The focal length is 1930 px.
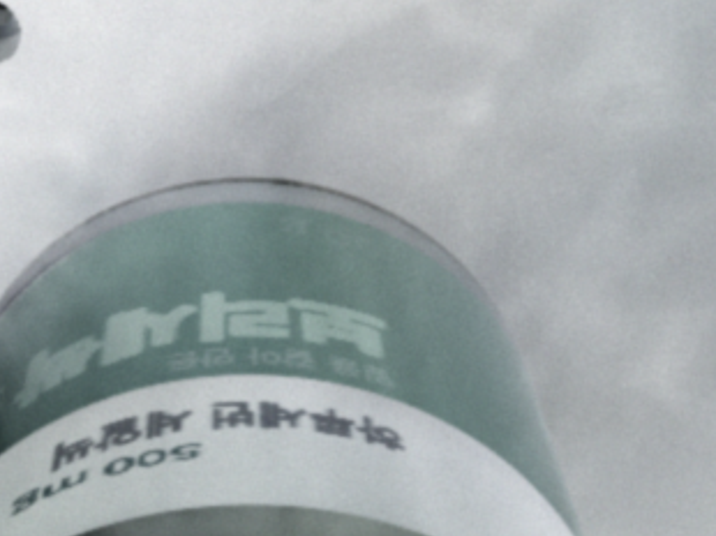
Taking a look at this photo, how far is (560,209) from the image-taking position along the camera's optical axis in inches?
9.62

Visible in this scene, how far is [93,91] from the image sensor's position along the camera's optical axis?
9.23 inches

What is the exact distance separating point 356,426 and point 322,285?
28mm

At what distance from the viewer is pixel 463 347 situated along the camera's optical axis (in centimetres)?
17.6

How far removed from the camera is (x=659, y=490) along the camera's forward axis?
0.260m

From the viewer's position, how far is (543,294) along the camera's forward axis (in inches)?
9.78

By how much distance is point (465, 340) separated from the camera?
179 millimetres

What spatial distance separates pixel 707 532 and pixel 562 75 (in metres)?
0.068

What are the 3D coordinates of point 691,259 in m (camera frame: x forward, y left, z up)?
(0.248, -0.042, 0.001)

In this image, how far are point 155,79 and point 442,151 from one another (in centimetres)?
3.7

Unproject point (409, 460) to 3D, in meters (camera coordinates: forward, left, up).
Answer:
(0.145, -0.004, -0.015)

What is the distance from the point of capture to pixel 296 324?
0.164m

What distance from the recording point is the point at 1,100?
234 millimetres

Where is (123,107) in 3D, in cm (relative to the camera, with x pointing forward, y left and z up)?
(23.6, 2.9, 2.0)

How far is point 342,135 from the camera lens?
23.9 centimetres

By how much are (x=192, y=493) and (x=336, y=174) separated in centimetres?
10.9
